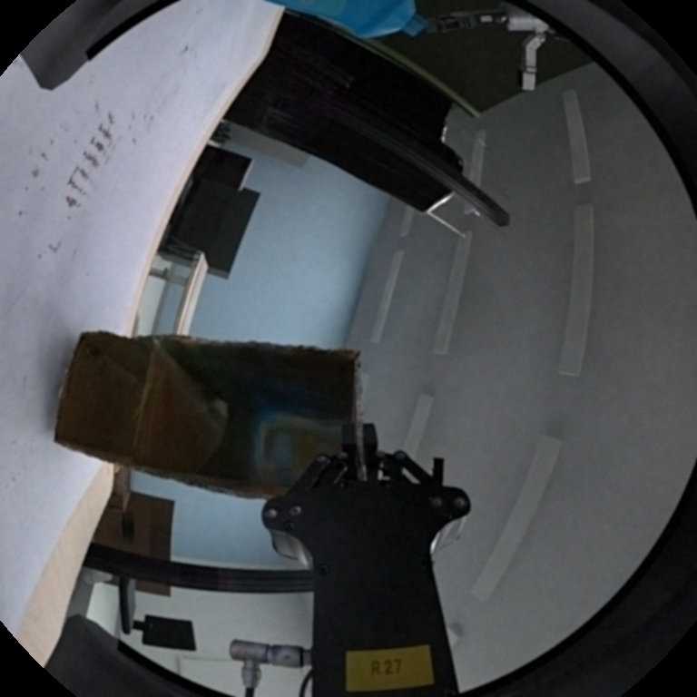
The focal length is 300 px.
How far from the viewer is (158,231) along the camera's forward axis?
407 millimetres

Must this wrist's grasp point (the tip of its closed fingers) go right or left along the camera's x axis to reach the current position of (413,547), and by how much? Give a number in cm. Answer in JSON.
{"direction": "right", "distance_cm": 1.9}

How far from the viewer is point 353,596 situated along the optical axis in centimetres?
7.8

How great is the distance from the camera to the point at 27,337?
0.121 meters

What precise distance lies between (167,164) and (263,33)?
0.316 meters

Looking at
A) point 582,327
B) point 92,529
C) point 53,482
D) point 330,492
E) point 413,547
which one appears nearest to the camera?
point 413,547

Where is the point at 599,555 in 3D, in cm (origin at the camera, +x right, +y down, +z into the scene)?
(138.3, 114.3, 98.5)

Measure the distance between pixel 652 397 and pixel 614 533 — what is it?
0.762 m

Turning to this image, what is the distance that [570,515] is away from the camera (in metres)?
1.258

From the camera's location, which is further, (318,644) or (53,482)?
(53,482)

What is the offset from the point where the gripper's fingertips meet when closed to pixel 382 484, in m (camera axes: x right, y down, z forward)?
(0.010, 0.010, -0.051)

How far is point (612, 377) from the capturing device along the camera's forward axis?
50.83 inches

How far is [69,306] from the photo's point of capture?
17.6cm

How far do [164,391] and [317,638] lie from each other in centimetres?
20.1

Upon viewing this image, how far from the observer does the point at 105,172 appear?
0.516 ft

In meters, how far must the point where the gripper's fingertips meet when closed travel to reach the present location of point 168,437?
0.151

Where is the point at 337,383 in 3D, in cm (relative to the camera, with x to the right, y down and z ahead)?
(-0.9, 2.7, 23.6)

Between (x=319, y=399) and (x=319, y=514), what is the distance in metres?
0.176

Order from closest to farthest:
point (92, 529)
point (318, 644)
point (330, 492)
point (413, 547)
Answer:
point (318, 644), point (413, 547), point (330, 492), point (92, 529)

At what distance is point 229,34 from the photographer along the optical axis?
202 millimetres

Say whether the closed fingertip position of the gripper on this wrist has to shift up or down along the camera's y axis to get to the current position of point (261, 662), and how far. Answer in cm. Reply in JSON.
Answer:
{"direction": "down", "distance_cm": 5.3}

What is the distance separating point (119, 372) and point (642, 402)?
2.024m

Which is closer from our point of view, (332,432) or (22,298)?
(22,298)

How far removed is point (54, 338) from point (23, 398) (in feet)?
0.193

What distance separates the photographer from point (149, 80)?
0.447ft

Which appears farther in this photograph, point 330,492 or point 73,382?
point 73,382

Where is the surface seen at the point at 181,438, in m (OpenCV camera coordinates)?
(-0.142, 0.077, 0.226)
